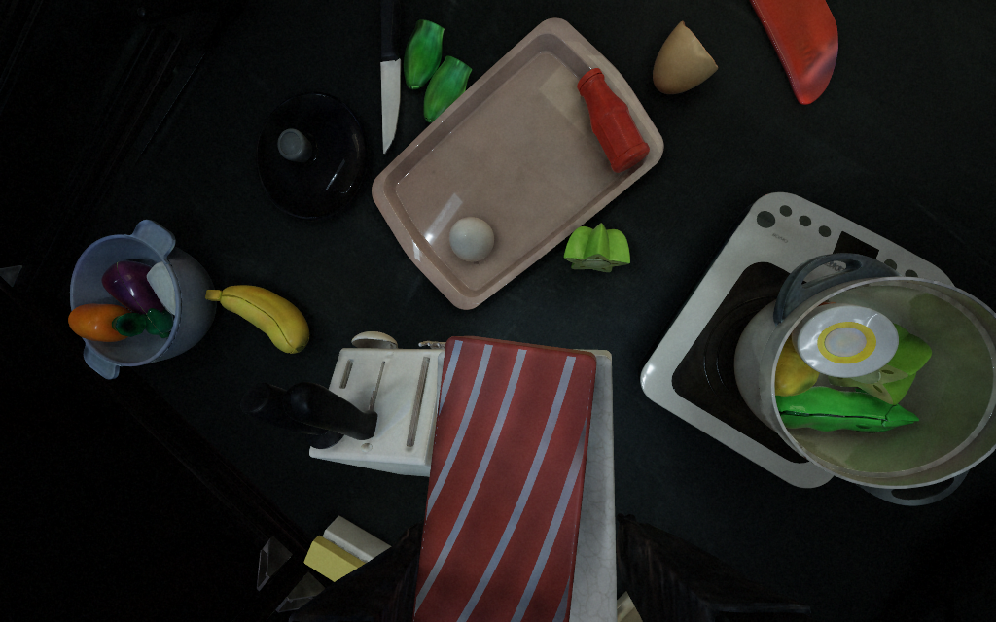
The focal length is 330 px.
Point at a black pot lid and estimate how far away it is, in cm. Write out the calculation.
Position in the image: (329, 147)
Opposite edges: (313, 91), (313, 220)
Size in the image = 220 - 91 = 129 px
Real size ≈ 11.9 cm
Distance from the camera = focal length * real size / size in the image = 330 * 11.9 / 129 = 30.4 cm
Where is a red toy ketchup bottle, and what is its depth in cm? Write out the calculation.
Position in the image: (616, 123)
Opposite edges: (586, 73), (634, 165)
Size in the image = sqrt((634 - 586)^2 + (165 - 73)^2) = 104 px
Real size ≈ 7.8 cm
Distance from the camera = focal length * real size / size in the image = 330 * 7.8 / 104 = 24.8 cm
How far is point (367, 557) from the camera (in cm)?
31.1
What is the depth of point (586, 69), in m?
0.265
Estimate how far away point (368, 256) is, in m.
0.315
